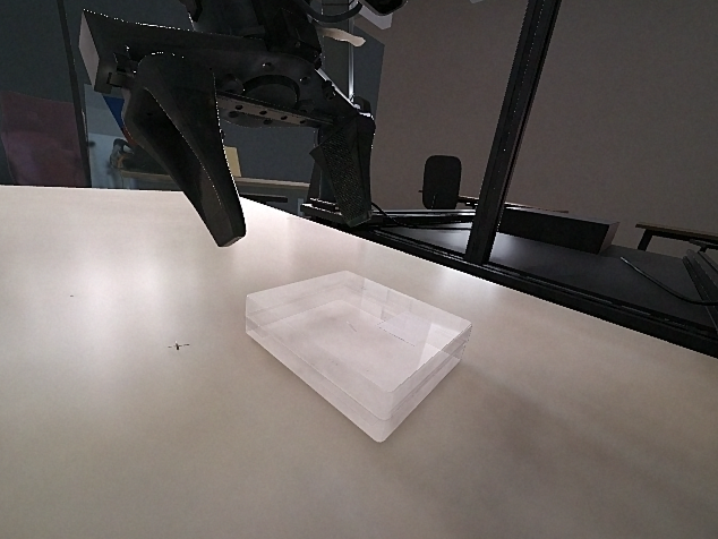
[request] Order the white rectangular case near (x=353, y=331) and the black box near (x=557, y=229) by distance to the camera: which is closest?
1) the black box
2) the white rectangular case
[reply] 2
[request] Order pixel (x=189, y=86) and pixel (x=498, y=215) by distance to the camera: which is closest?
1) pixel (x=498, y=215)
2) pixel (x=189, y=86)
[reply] 2
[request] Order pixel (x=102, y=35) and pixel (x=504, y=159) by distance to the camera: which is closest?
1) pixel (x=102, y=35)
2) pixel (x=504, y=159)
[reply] 1
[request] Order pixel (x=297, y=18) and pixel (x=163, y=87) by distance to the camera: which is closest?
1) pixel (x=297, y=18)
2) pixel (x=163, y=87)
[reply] 2
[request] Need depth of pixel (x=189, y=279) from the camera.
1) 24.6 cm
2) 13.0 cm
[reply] 1
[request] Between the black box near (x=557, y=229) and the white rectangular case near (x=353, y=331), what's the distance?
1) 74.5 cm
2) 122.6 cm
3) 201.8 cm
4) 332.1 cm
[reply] 1
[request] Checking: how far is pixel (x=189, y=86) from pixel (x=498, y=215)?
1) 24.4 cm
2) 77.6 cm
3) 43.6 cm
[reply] 3
